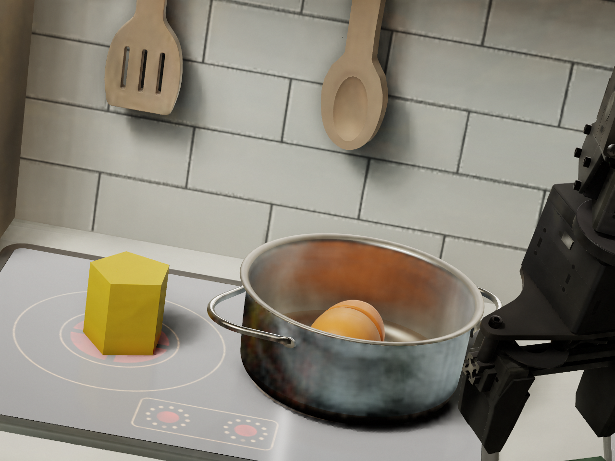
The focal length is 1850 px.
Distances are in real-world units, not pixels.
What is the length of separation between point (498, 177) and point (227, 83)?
0.16m

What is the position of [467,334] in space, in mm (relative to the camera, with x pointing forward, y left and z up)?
(902, -78, -51)

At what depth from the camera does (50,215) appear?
1.06 meters

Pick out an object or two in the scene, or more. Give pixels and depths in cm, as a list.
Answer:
- pot (341,377): 87.1 cm
- wooden slotted spatula (142,37): 98.8 cm
- wooden spoon (356,111): 99.3 cm
- yellow block (121,296): 90.9 cm

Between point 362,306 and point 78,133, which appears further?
point 78,133

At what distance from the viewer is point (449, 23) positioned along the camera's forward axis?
98.8cm

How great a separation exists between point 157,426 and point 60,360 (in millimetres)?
74

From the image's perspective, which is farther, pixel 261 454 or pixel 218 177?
pixel 218 177

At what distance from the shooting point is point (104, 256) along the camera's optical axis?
1033mm

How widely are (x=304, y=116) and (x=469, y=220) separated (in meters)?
0.11

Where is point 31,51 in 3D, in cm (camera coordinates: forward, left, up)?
(102.3, 15.3, 9.9)

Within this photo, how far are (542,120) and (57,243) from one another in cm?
27.8

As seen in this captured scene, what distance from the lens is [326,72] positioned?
3.305 feet

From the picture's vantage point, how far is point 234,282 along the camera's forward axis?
1.02 m

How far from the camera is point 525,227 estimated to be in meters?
1.03

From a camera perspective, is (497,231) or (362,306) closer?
(362,306)

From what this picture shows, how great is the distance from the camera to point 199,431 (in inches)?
34.12

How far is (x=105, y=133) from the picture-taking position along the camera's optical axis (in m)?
1.04
